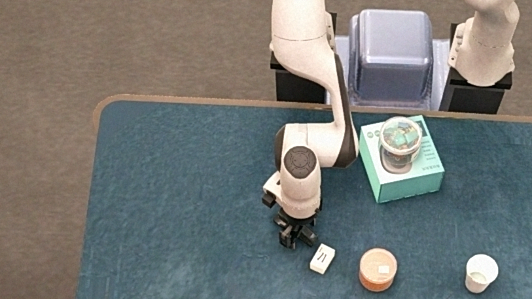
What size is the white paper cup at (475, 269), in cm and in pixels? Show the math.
True span ~ 7.1 cm
Edges: (467, 261), (489, 283)
Span in the image = sqrt((489 - 467)**2 + (283 - 261)**2) = 31 px
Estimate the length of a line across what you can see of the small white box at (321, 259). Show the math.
True span ~ 6.6 cm
Edges: (315, 270), (329, 247)
Span in the image = sqrt((329 - 315)**2 + (270 - 247)**2) = 27 px
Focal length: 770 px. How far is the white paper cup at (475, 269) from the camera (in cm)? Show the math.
Depth = focal length * true span / span in the image = 770 * 7.1 / 31 = 176.4 cm
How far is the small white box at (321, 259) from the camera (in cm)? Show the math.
Depth = focal length * true span / span in the image = 770 * 6.6 / 27 = 188.2 cm
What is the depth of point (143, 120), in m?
2.049
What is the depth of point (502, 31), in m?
1.956
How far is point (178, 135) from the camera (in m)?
2.033
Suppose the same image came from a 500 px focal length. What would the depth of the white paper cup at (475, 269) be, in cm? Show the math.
Depth = focal length * true span / span in the image = 500 * 7.1 / 31 = 114.5 cm
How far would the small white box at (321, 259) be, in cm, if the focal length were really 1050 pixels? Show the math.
Depth = focal length * true span / span in the image = 1050 * 6.6 / 27 = 256.7 cm
